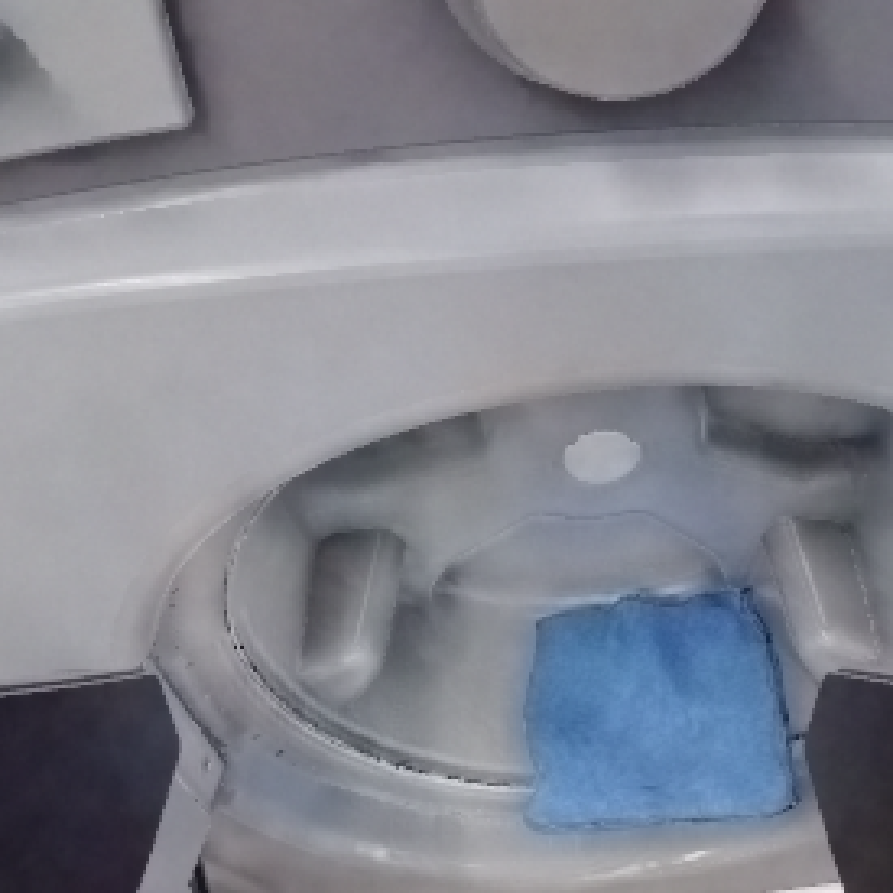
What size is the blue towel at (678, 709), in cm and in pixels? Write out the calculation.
Physical span ≈ 10.2 cm
Edge pixels: (522, 722), (785, 701)
Apparent span = √((785 − 522)² + (722 − 701)²) = 264 px
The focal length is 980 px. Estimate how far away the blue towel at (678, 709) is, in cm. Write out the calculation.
Distance from the camera = focal length × physical span / apparent span = 980 × 10.2 / 264 = 37.9 cm
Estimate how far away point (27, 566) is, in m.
0.20
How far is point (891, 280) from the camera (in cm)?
15.4
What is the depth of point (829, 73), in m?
0.14
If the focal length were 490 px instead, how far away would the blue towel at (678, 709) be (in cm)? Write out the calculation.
Distance from the camera = focal length × physical span / apparent span = 490 × 10.2 / 264 = 18.9 cm
